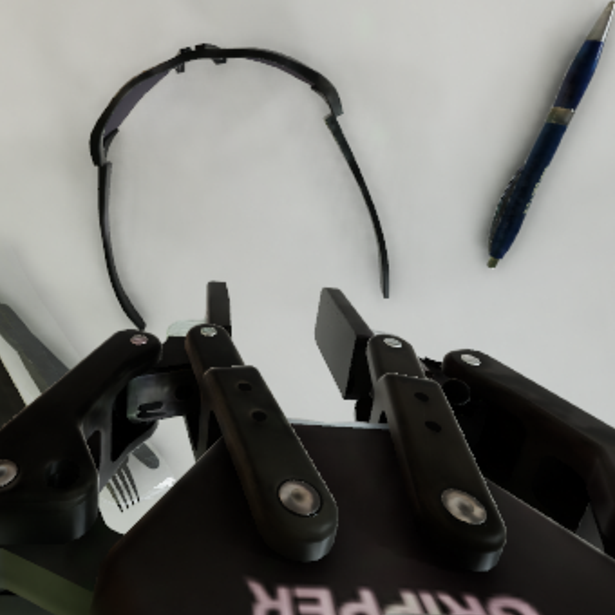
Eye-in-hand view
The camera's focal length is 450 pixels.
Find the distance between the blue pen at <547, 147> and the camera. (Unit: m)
around 0.268m

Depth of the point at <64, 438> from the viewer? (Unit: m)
around 0.078m

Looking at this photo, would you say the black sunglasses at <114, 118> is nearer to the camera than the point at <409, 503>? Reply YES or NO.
NO

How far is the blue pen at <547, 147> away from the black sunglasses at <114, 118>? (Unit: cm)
around 23.4cm

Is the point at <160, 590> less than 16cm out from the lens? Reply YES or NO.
YES

